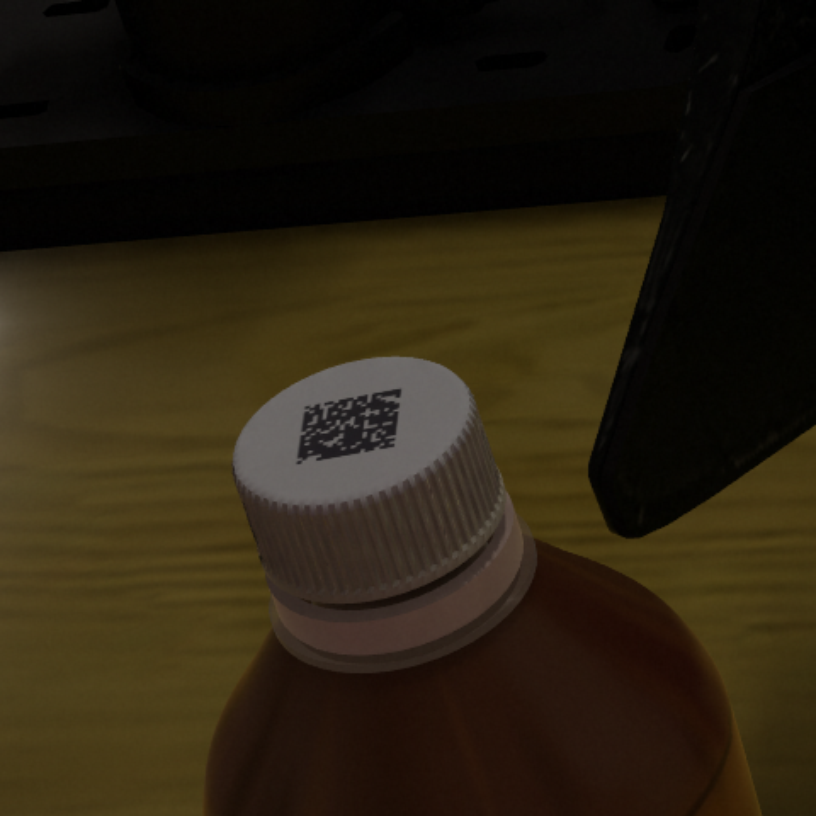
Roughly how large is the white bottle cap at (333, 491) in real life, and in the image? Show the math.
True size ≈ 2.9 cm
Opposite edges: (248, 520), (487, 440)
Size in pixels = √((487 − 248)² + (520 − 440)²) = 252 px
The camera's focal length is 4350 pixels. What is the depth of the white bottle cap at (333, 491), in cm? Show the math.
Depth = focal length × true size ÷ size in pixels = 4350 × 2.9 ÷ 252 = 50.1 cm
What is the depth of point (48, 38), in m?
0.936
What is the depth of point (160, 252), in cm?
90.7
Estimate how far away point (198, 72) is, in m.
0.881
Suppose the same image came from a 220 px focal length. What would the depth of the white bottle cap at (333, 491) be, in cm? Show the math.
Depth = focal length × true size ÷ size in pixels = 220 × 2.9 ÷ 252 = 2.5 cm
